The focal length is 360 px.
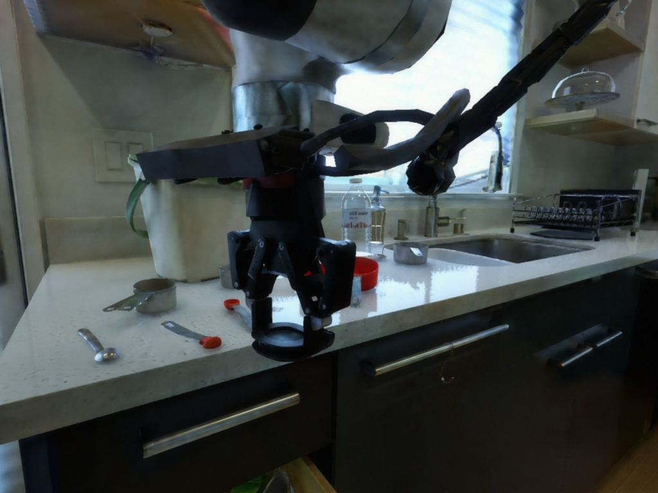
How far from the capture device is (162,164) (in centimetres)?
25.1

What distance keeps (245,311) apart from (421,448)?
42.0 centimetres

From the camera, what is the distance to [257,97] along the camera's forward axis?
10.47 inches

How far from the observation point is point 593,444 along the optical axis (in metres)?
1.144

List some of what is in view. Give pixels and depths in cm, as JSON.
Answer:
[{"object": "cake plate", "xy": [578, 101], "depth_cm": 168.3}, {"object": "black round lid", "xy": [279, 338], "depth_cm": 33.0}, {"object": "black dish rack", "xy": [615, 216], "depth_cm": 153.1}, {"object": "cabinet door", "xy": [599, 407], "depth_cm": 112.5}]

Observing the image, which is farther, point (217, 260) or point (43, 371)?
point (217, 260)

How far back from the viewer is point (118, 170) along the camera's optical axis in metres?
0.854

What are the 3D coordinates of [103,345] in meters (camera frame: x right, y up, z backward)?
(-0.254, -0.111, -0.401)

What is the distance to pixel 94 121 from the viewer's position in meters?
0.819

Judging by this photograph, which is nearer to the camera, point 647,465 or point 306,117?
point 306,117

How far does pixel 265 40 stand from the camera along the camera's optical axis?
26.1cm

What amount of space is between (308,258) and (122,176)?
30.02 inches

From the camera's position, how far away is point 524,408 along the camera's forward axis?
0.841 m

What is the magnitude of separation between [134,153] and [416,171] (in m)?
0.935

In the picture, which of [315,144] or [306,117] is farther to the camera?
[306,117]

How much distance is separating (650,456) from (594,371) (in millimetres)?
882

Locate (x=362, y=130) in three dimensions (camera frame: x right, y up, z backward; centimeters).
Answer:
(2.7, 9.3, -28.5)

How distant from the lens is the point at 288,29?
186mm
